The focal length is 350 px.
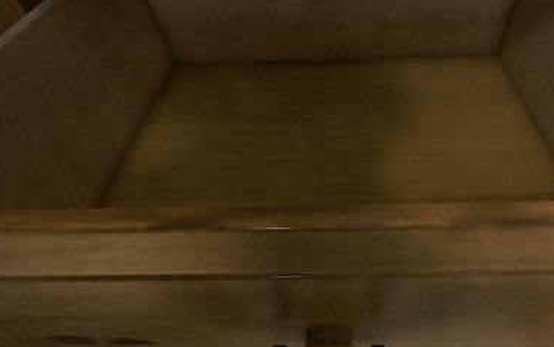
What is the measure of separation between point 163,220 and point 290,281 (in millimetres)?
54

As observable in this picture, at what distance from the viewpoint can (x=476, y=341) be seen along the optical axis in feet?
0.620

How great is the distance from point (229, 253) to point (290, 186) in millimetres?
218

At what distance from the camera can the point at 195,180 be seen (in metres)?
0.378

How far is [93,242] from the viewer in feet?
0.471

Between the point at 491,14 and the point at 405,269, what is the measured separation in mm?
437

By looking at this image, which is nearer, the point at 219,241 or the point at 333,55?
the point at 219,241

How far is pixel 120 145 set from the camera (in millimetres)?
416

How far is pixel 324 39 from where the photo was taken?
475mm

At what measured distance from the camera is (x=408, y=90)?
427 mm

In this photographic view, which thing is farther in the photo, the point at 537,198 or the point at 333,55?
the point at 333,55

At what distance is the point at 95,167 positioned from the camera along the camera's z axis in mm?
377

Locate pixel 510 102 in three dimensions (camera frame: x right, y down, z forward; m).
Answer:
(0.289, -0.088, 0.385)

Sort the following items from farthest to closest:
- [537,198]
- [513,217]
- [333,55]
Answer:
1. [333,55]
2. [537,198]
3. [513,217]

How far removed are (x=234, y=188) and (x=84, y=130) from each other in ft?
0.480

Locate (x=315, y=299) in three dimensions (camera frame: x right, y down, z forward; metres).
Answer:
(0.019, 0.056, 0.155)

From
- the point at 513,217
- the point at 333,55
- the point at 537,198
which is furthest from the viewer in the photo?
the point at 333,55

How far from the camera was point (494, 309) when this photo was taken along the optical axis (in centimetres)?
15.0

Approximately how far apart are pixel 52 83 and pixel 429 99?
38.4cm

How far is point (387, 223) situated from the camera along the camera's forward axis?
120 millimetres

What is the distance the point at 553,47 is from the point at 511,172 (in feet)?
0.455

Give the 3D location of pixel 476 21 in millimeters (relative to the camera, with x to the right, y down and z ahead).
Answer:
(266, -202, 421)
